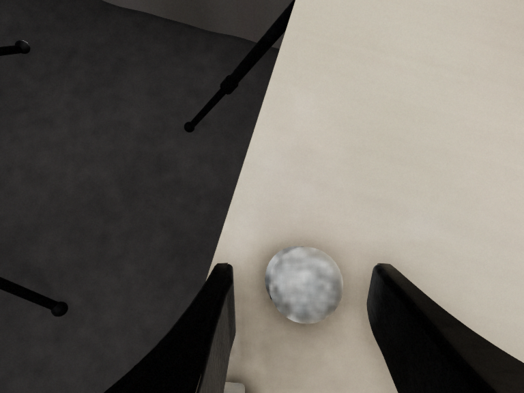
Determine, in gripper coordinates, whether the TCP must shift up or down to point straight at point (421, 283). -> down
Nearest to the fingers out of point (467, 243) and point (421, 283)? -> point (421, 283)
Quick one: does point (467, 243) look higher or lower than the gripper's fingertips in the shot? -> higher
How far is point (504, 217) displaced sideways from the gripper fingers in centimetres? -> 9.6 cm right
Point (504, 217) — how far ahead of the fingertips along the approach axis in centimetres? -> 3.5 cm
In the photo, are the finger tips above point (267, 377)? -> yes
